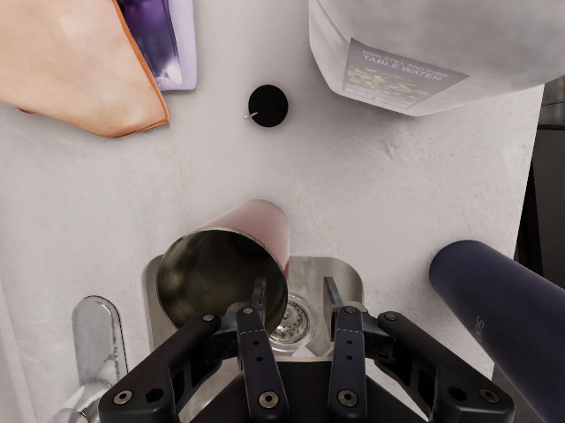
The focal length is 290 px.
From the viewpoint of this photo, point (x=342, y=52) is sixteen centimetres away.
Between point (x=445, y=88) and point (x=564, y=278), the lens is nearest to point (x=445, y=88).
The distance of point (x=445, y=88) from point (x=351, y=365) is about fifteen centimetres.
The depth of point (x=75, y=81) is twenty-six centimetres.
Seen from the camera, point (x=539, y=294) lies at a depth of twenty centimetres.
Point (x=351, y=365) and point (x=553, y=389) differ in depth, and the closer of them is point (x=351, y=365).
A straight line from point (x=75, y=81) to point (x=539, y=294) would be forty centimetres long.
